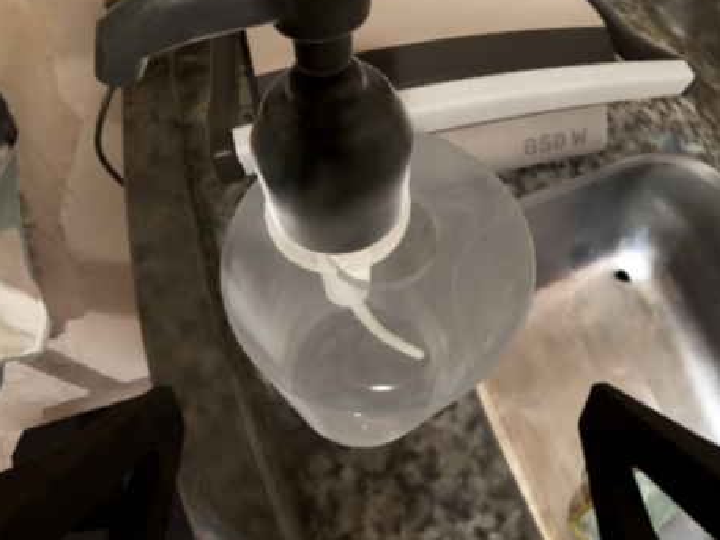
(1) distance camera the clear soap bottle near column 347, row 325
(in inches)
Solution: 3.5 in
(2) distance camera the spot at column 342, row 178
(in inches)
Solution: 2.7 in
(3) distance camera the spot at column 290, row 221
(in inches)
Solution: 3.2 in
(4) distance camera the spot at column 602, row 309
(in inches)
Solution: 15.9 in
(5) distance camera the spot at column 637, row 337
(in inches)
Solution: 15.4 in
